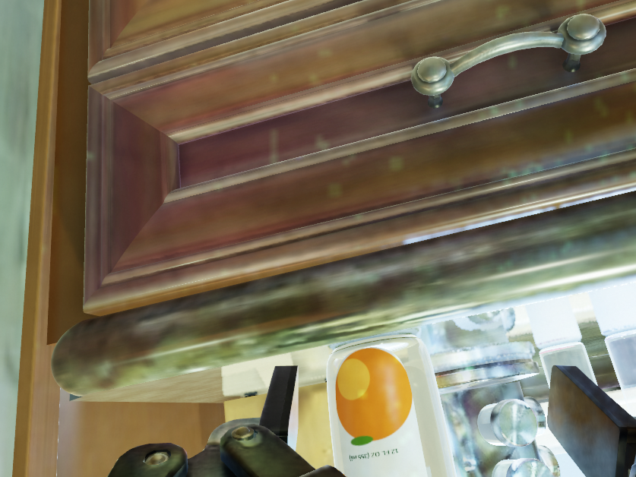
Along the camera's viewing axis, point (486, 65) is twenty-eight centimetres out.
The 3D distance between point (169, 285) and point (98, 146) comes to eleven centimetres.
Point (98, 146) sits thirty-three centimetres from the camera.
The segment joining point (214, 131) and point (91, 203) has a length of nine centimetres.
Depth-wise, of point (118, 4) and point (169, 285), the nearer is point (169, 285).
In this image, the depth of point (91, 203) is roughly thirty-one centimetres.
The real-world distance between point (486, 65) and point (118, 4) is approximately twenty-six centimetres.
